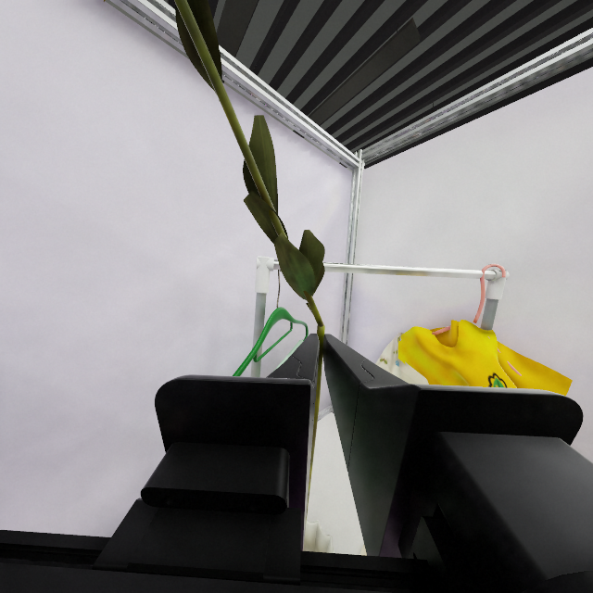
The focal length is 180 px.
camera distance the spot at pixel (48, 324) minus the artificial flower stem seen at (202, 50): 8.9 in
camera distance the spot at pixel (69, 525) minus the spot at pixel (35, 120): 2.7 in
3D distance between the spot at pixel (244, 211) and the artificial flower stem seen at (202, 50): 17.0 in
the clothes rack seen at (464, 273) camera range: 13.7 in
camera-to-spot at pixel (244, 211) distance: 17.8 in
the green clothes hanger seen at (281, 313) depth from viewpoint: 12.6 in
